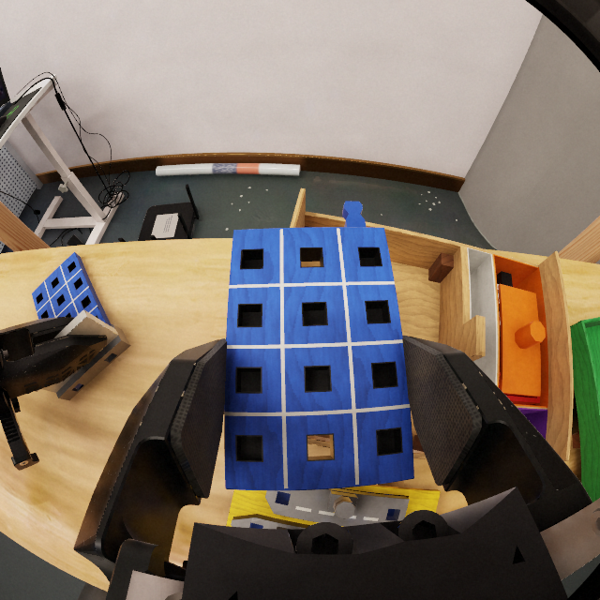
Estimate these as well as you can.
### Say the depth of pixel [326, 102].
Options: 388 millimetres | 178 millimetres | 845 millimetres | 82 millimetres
845 millimetres

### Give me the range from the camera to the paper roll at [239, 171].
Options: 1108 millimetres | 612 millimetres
1108 millimetres

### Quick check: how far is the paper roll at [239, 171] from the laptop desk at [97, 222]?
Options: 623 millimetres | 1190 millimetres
623 millimetres

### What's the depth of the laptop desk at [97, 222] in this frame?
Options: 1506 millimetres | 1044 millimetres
1044 millimetres

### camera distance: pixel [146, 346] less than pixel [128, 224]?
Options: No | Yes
Yes

